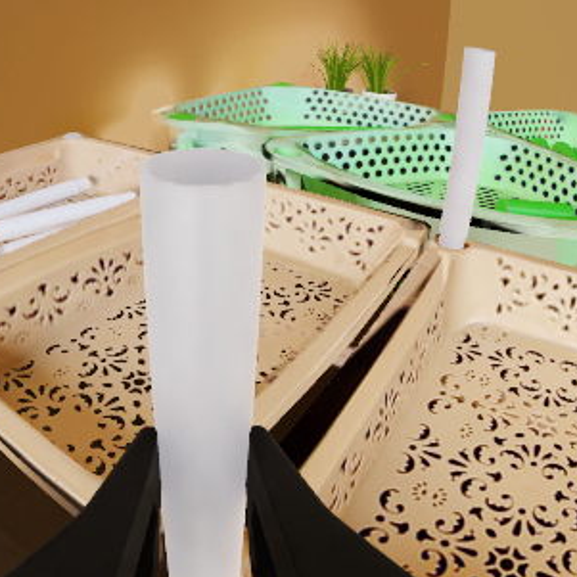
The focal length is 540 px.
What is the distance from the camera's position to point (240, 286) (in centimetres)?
8.0

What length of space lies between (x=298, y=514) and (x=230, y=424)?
26 mm

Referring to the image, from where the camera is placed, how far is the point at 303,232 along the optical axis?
40.5cm

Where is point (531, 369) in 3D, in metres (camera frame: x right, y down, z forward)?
(0.151, 0.054, 0.316)

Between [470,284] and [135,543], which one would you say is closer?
[135,543]

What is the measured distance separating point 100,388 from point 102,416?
0.02 metres

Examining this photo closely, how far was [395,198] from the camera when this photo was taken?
39.7 cm

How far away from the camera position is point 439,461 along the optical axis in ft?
0.83

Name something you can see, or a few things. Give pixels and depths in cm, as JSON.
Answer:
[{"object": "white tube", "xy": [206, 403], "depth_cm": 8.8}, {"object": "beige tray", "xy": [66, 301], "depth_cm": 32.1}]

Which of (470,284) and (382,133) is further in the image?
(382,133)

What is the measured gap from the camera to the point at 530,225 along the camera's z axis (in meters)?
0.37

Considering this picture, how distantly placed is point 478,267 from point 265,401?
0.634 feet

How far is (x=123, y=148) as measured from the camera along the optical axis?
0.48 meters

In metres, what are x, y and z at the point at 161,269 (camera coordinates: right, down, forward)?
(-0.018, -0.003, 0.077)

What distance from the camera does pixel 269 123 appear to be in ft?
2.56

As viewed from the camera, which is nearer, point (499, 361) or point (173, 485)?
point (173, 485)

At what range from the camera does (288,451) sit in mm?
189

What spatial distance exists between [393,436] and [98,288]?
208 mm
